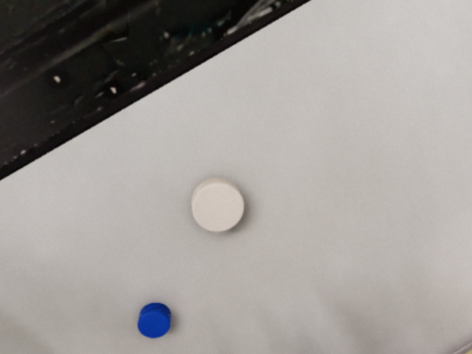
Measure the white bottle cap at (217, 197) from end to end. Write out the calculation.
Physical span: about 4.4 cm
Edge pixels: (217, 178), (217, 231)
Apparent span = 231 - 178 = 53 px
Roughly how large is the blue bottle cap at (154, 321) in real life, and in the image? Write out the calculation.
Physical span: about 3.2 cm
Edge pixels: (154, 302), (154, 338)
Apparent span = 338 - 302 = 36 px
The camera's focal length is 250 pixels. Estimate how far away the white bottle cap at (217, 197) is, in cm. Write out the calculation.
Depth = focal length * physical span / apparent span = 250 * 4.4 / 53 = 20.8 cm
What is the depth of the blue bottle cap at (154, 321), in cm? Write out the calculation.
Depth = focal length * physical span / apparent span = 250 * 3.2 / 36 = 22.2 cm
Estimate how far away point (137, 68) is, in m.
0.180
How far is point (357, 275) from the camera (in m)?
0.249
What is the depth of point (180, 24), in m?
0.174
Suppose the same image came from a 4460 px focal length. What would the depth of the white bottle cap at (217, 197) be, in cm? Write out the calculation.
Depth = focal length * physical span / apparent span = 4460 * 4.4 / 53 = 370.3 cm
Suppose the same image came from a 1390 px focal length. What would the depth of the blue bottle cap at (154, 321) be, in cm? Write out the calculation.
Depth = focal length * physical span / apparent span = 1390 * 3.2 / 36 = 123.6 cm
